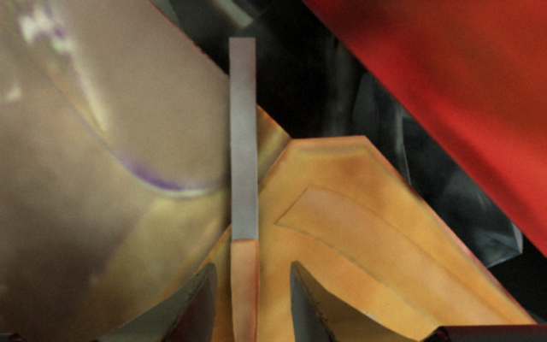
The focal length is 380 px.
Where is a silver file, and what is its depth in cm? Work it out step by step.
Position in the image: (248, 262)
Endpoints: (230, 189), (257, 189)
Apparent size = 257 - 230 = 27 px
True size ~ 1.1 cm
Distance = focal length * true size / apparent size = 380 * 1.1 / 27 = 15.5 cm
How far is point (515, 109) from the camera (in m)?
0.117
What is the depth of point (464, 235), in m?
0.807
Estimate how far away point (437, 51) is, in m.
0.124
